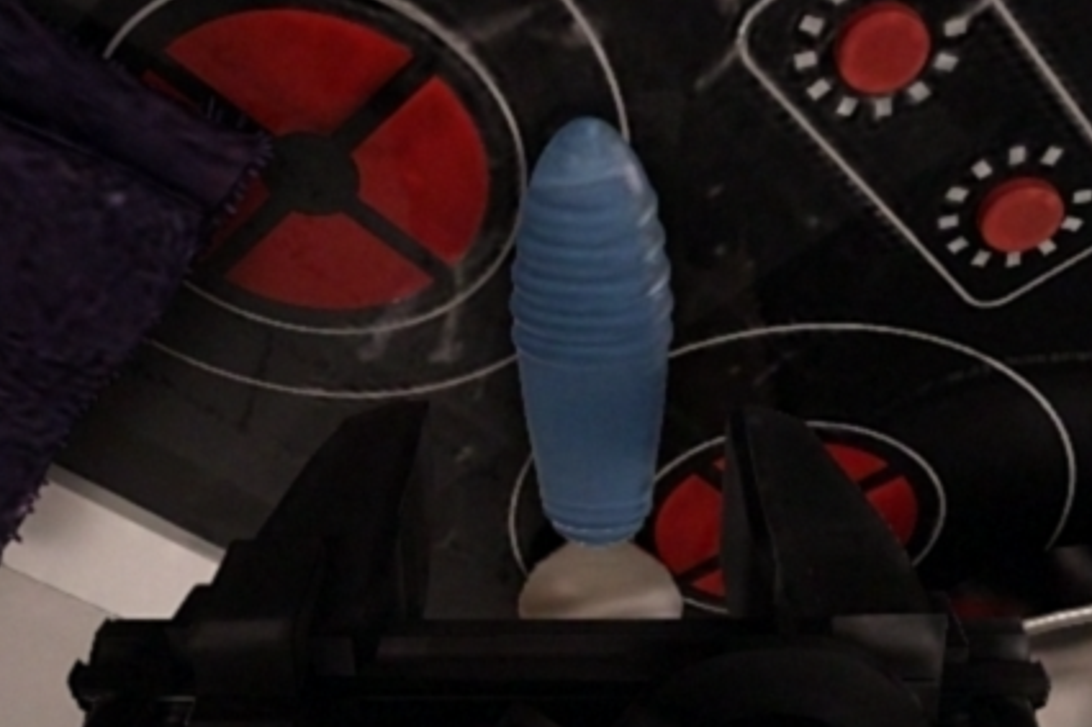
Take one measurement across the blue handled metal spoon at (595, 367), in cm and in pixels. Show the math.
Real size ≈ 2.2 cm
Endpoints: (519, 370), (667, 366)
Apparent size = sqrt((667 - 519)^2 + (370 - 366)^2) = 148 px
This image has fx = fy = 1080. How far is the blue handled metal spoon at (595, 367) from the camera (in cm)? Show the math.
Depth = focal length * real size / apparent size = 1080 * 2.2 / 148 = 16.1 cm
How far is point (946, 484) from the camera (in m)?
0.203
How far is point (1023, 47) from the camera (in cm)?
14.2
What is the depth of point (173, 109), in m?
0.142
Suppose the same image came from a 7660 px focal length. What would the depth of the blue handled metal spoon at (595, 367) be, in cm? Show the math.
Depth = focal length * real size / apparent size = 7660 * 2.2 / 148 = 113.9 cm
